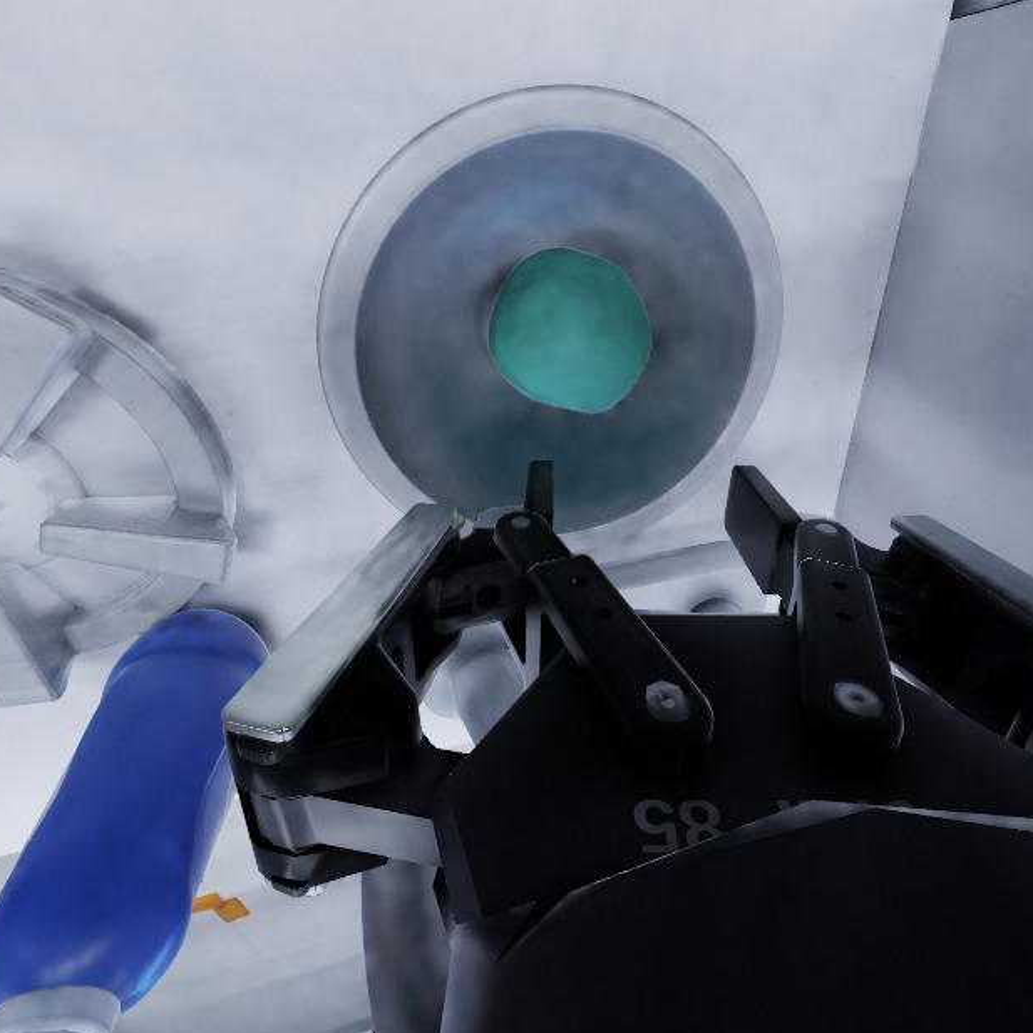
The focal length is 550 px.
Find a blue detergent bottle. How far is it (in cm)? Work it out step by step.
Position in the image: (146, 760)
Endpoints: (53, 790), (205, 867)
Apparent span = √((205 - 53)² + (867 - 790)²) = 170 px
Physical span ≈ 4.5 cm
Distance = focal length × physical span / apparent span = 550 × 4.5 / 170 = 14.6 cm
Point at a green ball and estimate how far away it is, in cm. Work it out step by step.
Position in the image: (596, 328)
Endpoints: (492, 306), (649, 353)
Apparent span = √((649 - 492)² + (353 - 306)²) = 164 px
Physical span ≈ 6.3 cm
Distance = focal length × physical span / apparent span = 550 × 6.3 / 164 = 21.1 cm
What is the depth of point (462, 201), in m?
0.196
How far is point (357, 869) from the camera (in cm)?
7.7
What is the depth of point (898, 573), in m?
0.119
